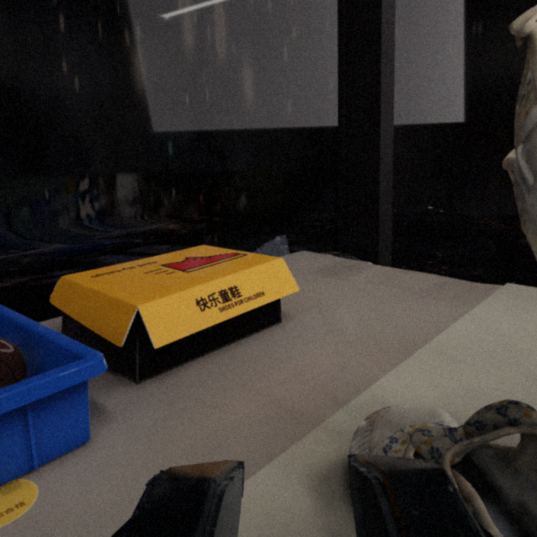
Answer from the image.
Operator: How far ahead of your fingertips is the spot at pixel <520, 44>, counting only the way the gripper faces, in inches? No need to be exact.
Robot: About 3 inches
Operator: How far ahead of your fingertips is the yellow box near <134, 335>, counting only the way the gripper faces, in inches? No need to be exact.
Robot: About 13 inches
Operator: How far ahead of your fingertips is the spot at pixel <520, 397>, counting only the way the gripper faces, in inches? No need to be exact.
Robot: About 12 inches
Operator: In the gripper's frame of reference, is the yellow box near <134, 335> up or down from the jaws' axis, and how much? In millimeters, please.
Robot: 55 millimeters down
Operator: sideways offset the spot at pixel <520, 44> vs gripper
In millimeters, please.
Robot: 77 millimeters right
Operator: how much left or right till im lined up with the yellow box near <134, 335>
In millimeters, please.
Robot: 138 millimeters left
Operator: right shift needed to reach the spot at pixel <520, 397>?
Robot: Yes
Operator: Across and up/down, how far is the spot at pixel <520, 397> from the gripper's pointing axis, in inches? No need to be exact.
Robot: 7 inches right, then 4 inches down
